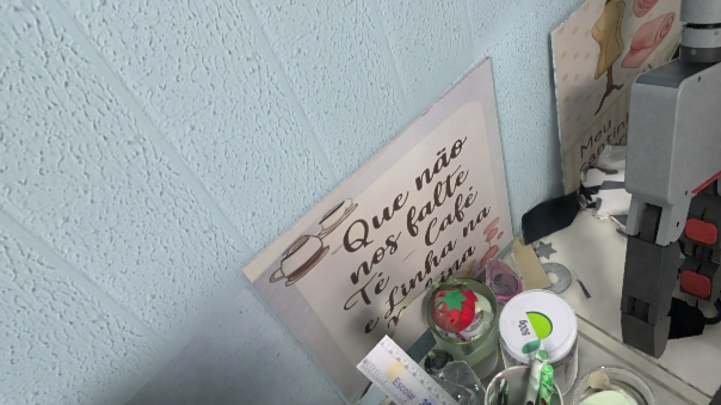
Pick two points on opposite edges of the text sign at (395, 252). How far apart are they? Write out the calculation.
Actual size ≈ 29.8 cm
Edge pixels: (296, 337), (502, 161)
Size in the image = √((502 - 296)² + (337 - 161)²) = 271 px
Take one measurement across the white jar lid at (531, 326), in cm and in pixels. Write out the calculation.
Actual size ≈ 8.3 cm
Edge pixels: (498, 326), (577, 326)
Size in the image = 577 - 498 = 79 px
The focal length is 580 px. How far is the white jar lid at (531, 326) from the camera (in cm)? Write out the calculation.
Distance = focal length · actual size / size in the image = 580 · 8.3 / 79 = 60.9 cm
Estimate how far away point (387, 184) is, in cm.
53.3
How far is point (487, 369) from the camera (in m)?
0.700
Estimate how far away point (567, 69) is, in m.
0.661
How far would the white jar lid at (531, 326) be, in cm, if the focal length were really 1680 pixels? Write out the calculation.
Distance = focal length · actual size / size in the image = 1680 · 8.3 / 79 = 176.5 cm
